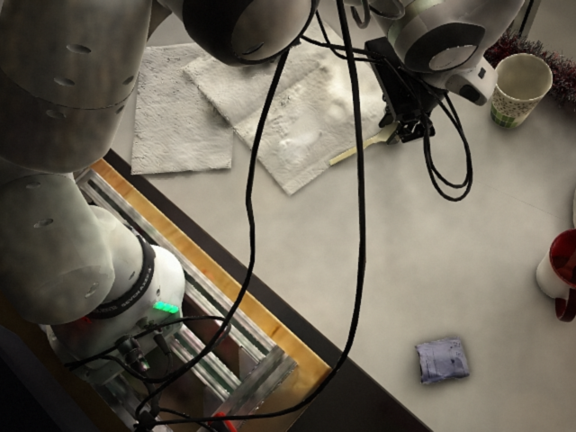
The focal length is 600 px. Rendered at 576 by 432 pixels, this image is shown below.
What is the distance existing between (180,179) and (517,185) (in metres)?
0.585

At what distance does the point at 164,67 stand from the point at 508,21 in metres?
0.663

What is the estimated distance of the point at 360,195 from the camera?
1.600 feet

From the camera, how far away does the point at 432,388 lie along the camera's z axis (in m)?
0.904

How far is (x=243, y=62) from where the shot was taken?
0.449 m

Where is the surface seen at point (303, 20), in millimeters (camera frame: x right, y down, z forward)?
(12, -145, 443)

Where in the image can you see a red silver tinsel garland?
[561, 76]

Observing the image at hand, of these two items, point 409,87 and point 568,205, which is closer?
point 409,87

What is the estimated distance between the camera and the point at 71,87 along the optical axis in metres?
0.448

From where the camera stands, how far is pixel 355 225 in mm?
1011

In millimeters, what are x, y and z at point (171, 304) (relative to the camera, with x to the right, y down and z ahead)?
(-170, 129, 871)

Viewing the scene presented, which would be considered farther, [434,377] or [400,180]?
[400,180]

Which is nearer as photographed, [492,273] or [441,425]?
[441,425]

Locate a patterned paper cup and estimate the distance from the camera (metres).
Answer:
(535, 76), 0.977 metres

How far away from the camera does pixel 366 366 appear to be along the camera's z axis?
92.8cm

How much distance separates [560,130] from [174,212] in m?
1.355

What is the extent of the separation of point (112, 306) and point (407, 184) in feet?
1.728

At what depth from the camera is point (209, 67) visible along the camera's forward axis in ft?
3.796

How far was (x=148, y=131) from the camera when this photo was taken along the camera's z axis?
44.33 inches

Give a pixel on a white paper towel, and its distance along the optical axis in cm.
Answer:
(165,115), 113.2 cm

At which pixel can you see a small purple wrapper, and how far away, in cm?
(441, 364), 89.9 cm
